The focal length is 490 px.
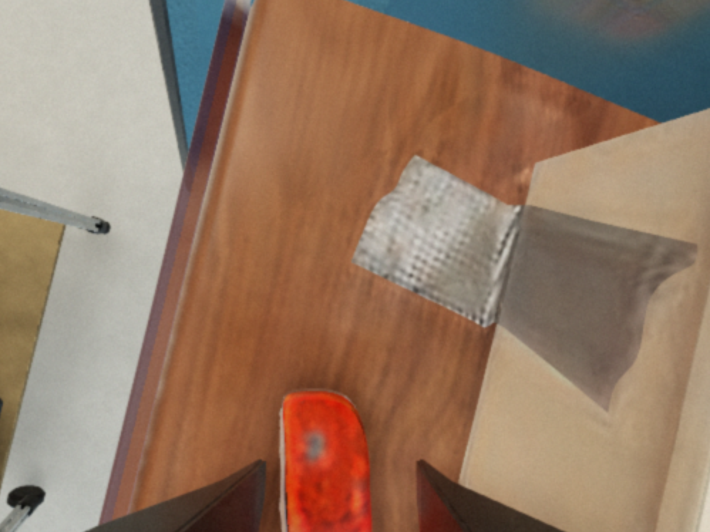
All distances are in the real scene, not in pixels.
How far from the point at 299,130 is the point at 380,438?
12.0 centimetres

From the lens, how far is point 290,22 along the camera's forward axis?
179 millimetres

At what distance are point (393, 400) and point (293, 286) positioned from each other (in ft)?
0.192

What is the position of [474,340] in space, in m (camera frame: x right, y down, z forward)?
(0.048, 0.030, 0.196)

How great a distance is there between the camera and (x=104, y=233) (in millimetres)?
870

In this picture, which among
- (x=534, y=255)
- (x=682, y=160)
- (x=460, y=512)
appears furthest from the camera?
(x=534, y=255)

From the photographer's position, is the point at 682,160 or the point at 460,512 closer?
the point at 460,512

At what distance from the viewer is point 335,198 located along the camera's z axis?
18.2 centimetres

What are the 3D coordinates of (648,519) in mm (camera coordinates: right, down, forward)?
(69, 60, 113)

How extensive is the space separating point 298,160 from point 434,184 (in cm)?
5.3

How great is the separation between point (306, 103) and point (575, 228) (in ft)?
0.341

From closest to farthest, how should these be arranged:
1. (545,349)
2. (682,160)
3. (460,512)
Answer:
(460,512) < (682,160) < (545,349)

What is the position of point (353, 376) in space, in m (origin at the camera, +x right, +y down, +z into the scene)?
(0.000, 0.042, 0.184)

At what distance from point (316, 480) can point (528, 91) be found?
169mm

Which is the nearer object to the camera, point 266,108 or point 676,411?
point 676,411

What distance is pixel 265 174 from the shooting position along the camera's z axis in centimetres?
17.6

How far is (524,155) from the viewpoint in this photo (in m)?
0.201

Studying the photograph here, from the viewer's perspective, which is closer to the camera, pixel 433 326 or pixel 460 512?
pixel 460 512

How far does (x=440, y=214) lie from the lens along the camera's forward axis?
0.192m

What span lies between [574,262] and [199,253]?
0.417 feet

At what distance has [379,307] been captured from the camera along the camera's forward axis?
0.186 m

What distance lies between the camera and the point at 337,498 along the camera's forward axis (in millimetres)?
153

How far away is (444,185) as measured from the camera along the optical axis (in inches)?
7.57
